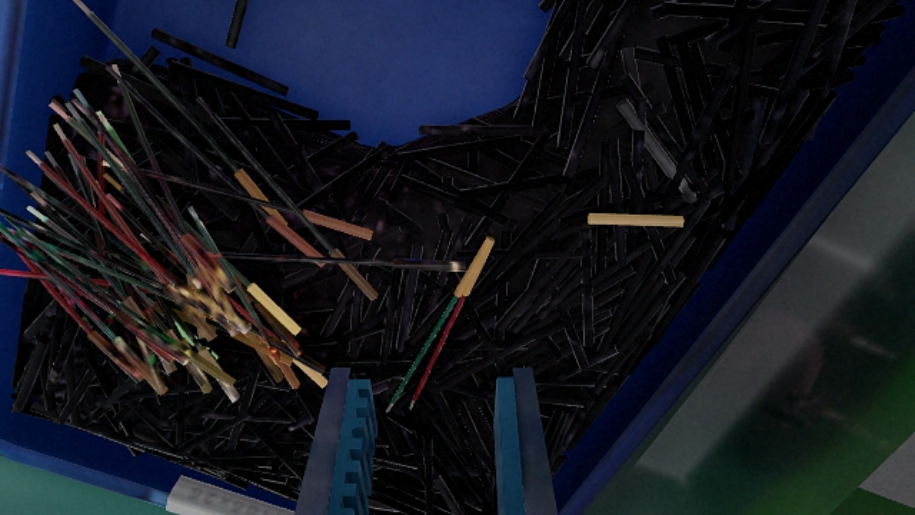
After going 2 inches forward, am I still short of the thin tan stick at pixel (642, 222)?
no
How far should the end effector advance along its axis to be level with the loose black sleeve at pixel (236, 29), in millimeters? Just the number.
62
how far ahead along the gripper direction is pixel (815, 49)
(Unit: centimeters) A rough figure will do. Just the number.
4
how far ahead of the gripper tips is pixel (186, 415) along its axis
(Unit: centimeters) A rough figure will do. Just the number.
2
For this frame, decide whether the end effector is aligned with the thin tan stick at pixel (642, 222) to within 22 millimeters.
no
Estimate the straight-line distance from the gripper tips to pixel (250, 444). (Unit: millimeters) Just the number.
75
